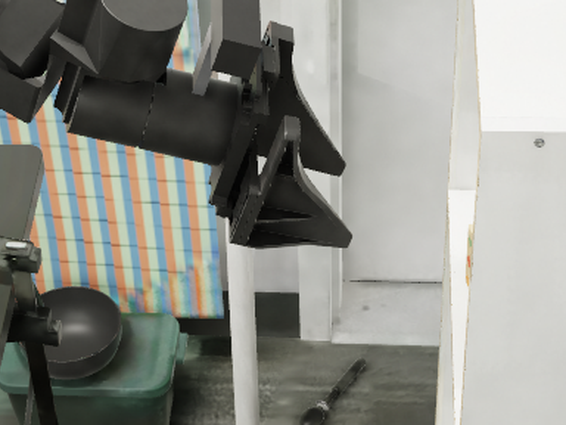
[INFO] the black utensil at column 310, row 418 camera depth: 2.57m.
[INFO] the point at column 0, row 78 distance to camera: 1.06m.
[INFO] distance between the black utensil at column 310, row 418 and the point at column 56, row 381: 0.40m.
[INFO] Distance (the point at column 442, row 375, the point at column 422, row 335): 1.25m.
